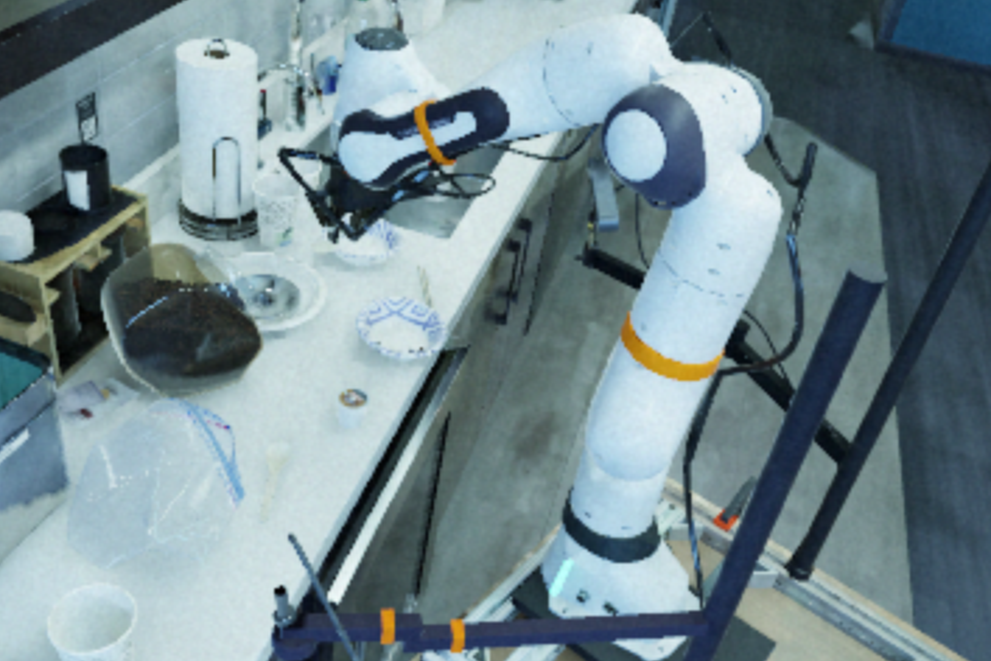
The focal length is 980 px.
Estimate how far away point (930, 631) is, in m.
2.41
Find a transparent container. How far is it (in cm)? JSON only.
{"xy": [169, 345], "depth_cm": 139.0}
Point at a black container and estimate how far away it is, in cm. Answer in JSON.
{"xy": [96, 200], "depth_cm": 146.5}
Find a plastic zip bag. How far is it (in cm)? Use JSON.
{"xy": [180, 480], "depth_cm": 123.5}
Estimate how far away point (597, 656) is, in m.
1.26
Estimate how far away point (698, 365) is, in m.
1.07
